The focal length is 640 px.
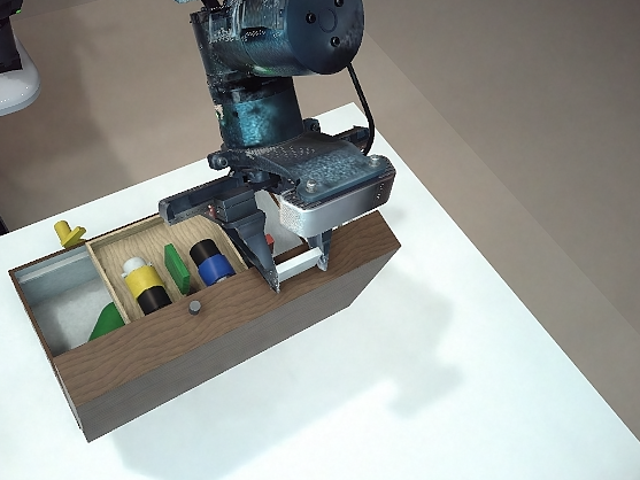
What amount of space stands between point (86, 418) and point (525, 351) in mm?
514

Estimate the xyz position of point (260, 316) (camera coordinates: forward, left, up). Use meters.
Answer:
(0.478, 0.044, -0.057)

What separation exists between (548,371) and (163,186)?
1.678ft

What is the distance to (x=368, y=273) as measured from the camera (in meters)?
0.564

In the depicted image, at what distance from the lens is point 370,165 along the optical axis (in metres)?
0.389

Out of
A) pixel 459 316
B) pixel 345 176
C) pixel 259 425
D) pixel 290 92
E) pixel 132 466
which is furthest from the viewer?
pixel 459 316

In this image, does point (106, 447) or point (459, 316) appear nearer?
point (106, 447)

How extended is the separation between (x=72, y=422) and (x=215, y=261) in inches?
8.21

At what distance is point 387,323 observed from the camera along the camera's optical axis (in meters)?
0.750

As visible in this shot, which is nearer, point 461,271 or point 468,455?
point 468,455

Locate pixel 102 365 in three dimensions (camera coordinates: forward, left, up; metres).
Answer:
(0.433, 0.147, -0.085)

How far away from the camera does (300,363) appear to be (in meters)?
0.703

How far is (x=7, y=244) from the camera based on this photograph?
0.708 meters

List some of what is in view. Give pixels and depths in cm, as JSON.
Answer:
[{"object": "yellow eyepiece", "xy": [144, 293], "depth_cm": 60.4}]

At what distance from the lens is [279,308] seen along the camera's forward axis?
1.608 ft

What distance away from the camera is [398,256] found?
80.3cm

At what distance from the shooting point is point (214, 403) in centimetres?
66.1

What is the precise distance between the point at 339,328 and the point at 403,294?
96 millimetres
